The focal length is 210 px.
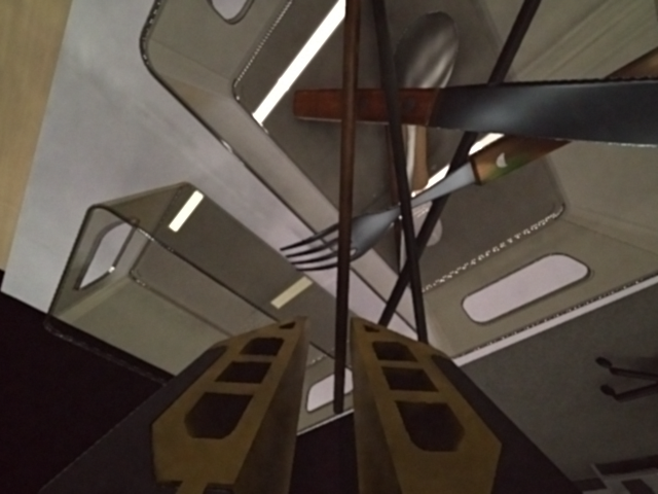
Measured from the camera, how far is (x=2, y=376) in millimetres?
666

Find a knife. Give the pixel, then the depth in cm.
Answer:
(578, 102), 6.5 cm

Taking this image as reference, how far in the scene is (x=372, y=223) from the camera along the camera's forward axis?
99 mm

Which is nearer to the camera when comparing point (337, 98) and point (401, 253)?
point (337, 98)

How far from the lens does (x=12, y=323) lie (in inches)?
29.73

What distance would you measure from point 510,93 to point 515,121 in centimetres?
1.0

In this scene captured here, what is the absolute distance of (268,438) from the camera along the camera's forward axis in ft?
0.139

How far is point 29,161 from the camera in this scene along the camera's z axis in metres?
0.202

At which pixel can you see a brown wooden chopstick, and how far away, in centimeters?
(339, 347), 8.8 centimeters

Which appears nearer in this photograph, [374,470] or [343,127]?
[374,470]

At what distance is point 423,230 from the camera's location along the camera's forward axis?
107 millimetres

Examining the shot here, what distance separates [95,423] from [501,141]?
133.0 centimetres

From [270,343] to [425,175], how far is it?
15.4 centimetres

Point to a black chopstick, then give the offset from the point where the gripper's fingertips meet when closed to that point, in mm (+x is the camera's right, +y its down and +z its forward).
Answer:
(402, 185), offset (33, -63, 1)

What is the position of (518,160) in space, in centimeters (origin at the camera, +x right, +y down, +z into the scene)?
(7.7, -3.5, 8.4)

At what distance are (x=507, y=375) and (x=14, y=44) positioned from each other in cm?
206.4

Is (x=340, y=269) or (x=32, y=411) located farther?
(x=32, y=411)

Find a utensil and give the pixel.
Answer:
[419, 156]

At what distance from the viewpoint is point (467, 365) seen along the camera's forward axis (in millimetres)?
1301

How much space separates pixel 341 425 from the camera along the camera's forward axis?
1.188 meters

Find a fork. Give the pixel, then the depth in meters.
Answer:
[509, 152], 0.082 meters

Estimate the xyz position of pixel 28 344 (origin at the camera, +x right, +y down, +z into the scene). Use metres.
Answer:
(-1.085, 0.351, 0.741)
